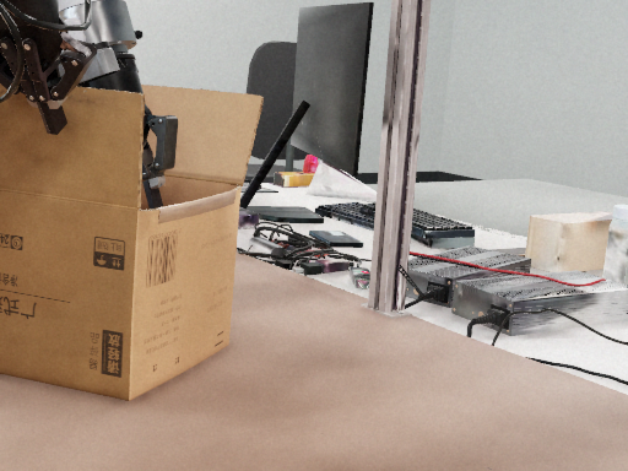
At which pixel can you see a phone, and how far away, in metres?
(347, 239), 1.929 metres

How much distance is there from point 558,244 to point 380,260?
1.678 feet

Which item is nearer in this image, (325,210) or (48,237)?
(48,237)

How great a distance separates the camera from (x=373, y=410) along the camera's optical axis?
1042mm

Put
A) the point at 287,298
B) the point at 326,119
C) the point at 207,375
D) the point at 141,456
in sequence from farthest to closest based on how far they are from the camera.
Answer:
the point at 326,119 → the point at 287,298 → the point at 207,375 → the point at 141,456

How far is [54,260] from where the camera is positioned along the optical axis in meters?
1.014

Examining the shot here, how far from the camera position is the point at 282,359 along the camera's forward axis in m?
1.185

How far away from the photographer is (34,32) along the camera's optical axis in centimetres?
87.1

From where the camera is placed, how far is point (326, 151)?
208.3 cm

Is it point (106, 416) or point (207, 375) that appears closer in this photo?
point (106, 416)

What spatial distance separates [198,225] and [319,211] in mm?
1175

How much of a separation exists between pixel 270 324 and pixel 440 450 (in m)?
0.433

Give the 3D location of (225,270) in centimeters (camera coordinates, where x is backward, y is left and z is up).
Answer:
(-117.1, 10.5, -4.1)

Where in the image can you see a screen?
(342, 79)

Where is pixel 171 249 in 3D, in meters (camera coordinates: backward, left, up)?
(-1.035, 0.149, -0.015)

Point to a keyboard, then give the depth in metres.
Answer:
(357, 218), 2.147 metres

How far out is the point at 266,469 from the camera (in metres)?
0.876

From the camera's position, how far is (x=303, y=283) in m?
1.575

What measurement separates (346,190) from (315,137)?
39.4 centimetres

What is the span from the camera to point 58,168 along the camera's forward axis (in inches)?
39.23
